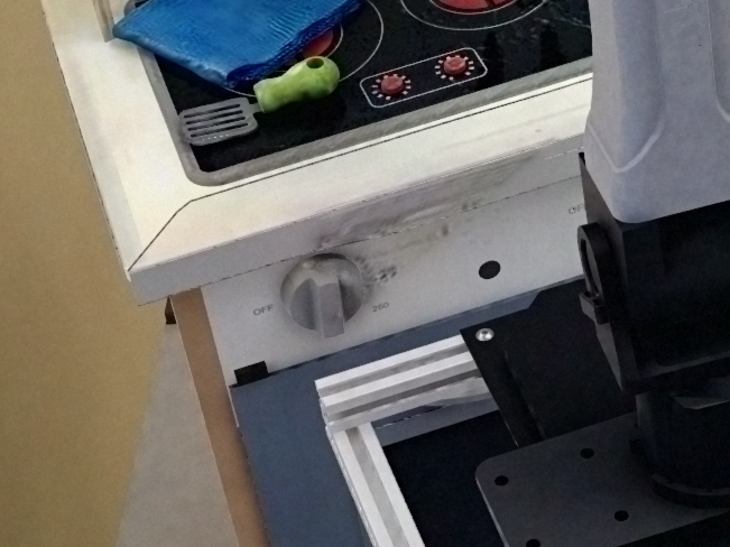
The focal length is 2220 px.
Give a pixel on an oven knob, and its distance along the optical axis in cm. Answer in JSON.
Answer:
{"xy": [331, 297], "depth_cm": 118.5}

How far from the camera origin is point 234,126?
3.988ft

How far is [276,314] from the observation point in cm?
121.0

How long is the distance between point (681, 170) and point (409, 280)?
37.5cm

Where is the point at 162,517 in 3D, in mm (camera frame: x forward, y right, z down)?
(1949, -179, 215)

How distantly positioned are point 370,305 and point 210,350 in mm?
92

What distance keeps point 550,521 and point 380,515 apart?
109 millimetres

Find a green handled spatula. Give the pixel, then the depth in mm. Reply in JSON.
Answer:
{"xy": [302, 76], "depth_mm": 1212}

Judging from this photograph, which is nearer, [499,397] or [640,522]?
[640,522]

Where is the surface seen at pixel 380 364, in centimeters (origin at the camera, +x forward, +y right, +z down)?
(108.1, 0.8, 4.5)

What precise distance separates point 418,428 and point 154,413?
79.2 cm

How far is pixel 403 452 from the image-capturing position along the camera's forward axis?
4.280 feet

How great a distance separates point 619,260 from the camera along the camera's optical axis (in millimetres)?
891

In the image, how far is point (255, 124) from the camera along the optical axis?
1.213 m

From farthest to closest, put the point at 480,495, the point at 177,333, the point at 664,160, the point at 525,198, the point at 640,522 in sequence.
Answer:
the point at 177,333, the point at 480,495, the point at 525,198, the point at 640,522, the point at 664,160

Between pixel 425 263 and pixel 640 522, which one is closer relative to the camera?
pixel 640 522

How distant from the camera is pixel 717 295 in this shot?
0.899 m

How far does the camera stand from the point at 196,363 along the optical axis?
3.989 feet

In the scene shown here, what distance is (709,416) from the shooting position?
91.6cm
